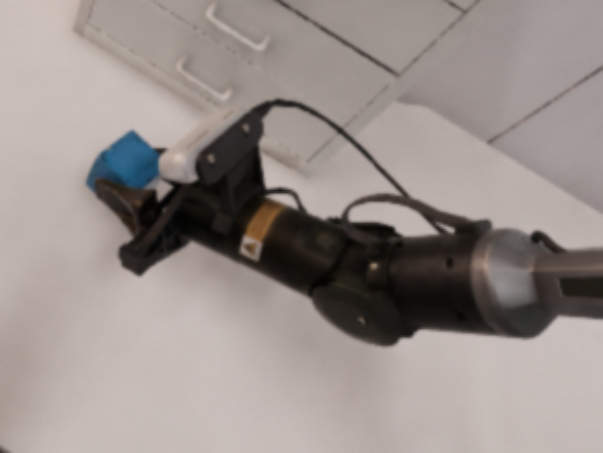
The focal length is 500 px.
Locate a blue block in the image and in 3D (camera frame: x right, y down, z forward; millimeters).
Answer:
(132, 169), at (-150, -50, 413)

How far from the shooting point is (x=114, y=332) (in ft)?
1.386

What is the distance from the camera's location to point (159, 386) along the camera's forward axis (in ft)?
1.405

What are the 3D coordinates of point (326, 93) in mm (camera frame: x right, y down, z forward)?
(15, -143, 553)

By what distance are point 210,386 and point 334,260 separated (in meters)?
0.185

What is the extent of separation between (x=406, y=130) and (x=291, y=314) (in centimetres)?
38.9

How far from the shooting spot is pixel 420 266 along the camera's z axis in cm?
32.3

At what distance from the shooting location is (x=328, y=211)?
2.117ft

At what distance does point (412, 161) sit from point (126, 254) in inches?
20.41

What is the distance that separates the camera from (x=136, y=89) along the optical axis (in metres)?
0.563

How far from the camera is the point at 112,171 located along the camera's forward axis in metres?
0.401

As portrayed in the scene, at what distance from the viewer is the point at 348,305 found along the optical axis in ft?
1.154

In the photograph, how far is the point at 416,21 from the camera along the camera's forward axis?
18.94 inches

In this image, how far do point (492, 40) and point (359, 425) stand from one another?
0.546 meters

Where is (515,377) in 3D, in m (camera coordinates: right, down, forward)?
(0.210, 0.161, 0.683)
